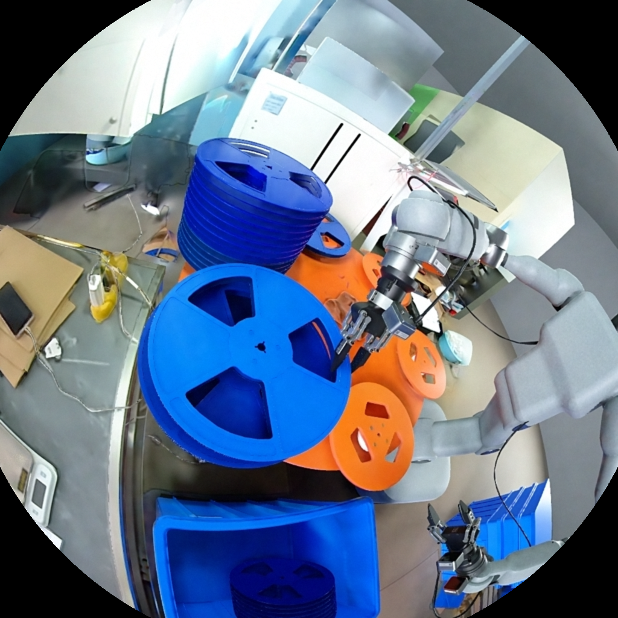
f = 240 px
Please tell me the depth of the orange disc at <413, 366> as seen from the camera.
28.4 inches

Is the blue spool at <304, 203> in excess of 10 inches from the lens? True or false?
true

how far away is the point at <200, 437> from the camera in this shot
9.2 inches

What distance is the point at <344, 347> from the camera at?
14.9 inches

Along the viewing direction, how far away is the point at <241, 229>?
16.0 inches

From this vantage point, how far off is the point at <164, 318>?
11.5 inches

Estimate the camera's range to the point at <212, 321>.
13.0 inches

